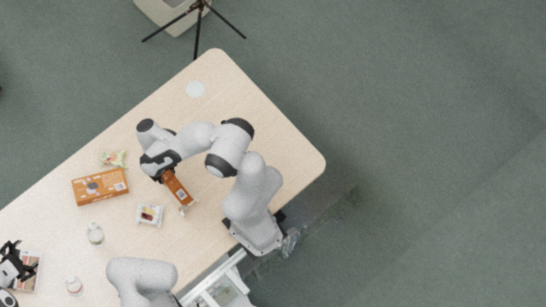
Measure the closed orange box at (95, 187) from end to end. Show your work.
Real size ≈ 20.9 cm
Edges: (74, 193), (126, 179)
Apparent size = √((126 − 74)² + (193 − 179)²) = 54 px
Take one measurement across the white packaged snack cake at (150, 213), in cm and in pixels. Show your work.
Real size ≈ 9.7 cm
Edges: (137, 212), (161, 215)
Apparent size = √((161 − 137)² + (215 − 212)²) = 24 px
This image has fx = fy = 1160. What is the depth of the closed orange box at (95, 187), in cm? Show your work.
Depth = focal length × real size / apparent size = 1160 × 20.9 / 54 = 449.0 cm
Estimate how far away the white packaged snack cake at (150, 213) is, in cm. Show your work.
Depth = focal length × real size / apparent size = 1160 × 9.7 / 24 = 468.8 cm
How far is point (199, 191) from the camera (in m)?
4.583
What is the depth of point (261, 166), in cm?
393.9
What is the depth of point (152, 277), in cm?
407.4
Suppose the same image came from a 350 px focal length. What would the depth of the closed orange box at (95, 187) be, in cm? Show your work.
Depth = focal length × real size / apparent size = 350 × 20.9 / 54 = 135.5 cm
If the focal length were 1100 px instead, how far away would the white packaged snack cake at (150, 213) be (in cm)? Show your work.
Depth = focal length × real size / apparent size = 1100 × 9.7 / 24 = 444.6 cm
